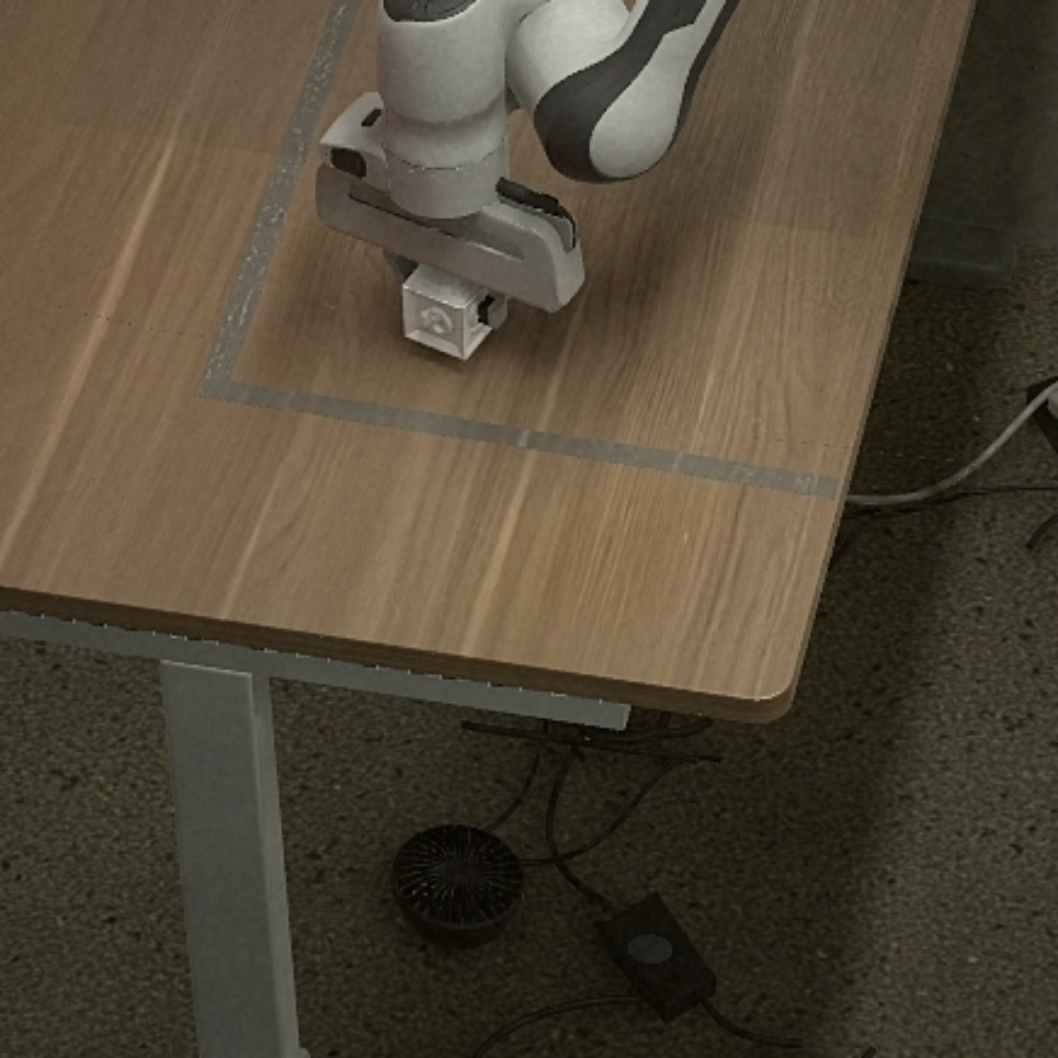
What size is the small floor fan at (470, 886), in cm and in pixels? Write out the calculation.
Physical size ≈ 11.7 cm
Edge pixels: (391, 886), (523, 886)
Size in pixels = 523 - 391 = 132 px
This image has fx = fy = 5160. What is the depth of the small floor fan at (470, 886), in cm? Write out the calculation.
Distance = focal length * physical size / size in pixels = 5160 * 11.7 / 132 = 457.4 cm
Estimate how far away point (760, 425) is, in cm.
361.4
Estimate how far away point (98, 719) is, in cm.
468.9
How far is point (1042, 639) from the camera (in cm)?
471.4
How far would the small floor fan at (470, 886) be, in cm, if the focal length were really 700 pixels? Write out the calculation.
Distance = focal length * physical size / size in pixels = 700 * 11.7 / 132 = 62.0 cm
